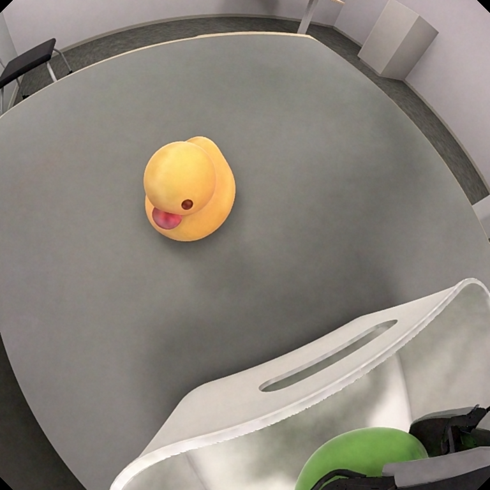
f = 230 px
### Verify: width of the yellow rubber duck at x=185, y=170 > 100 mm? (Y/N)
N

### Which is at a greater distance from the camera, the yellow rubber duck at x=185, y=170 or the office chair at x=51, y=73?
the office chair

